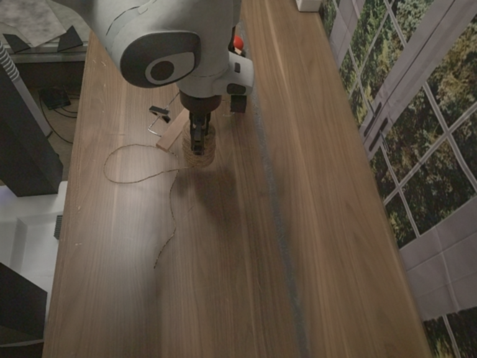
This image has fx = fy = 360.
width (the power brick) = 0.13 m.
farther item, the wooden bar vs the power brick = The power brick.
